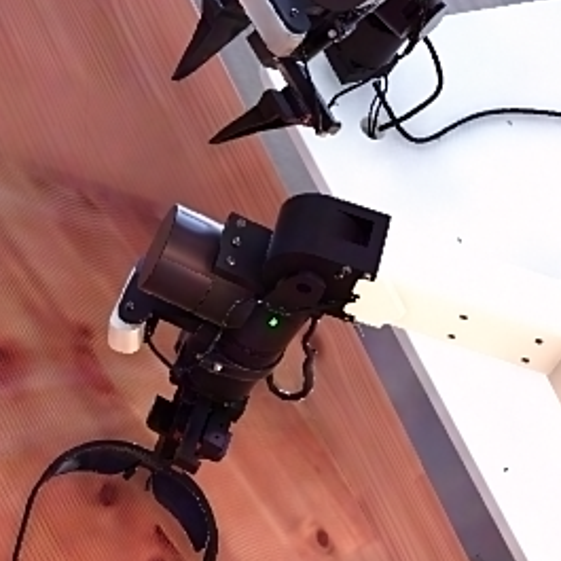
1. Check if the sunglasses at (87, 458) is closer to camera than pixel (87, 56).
yes
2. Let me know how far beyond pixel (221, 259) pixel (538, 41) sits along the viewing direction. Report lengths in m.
0.66 m
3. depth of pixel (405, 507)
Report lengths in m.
1.42 m
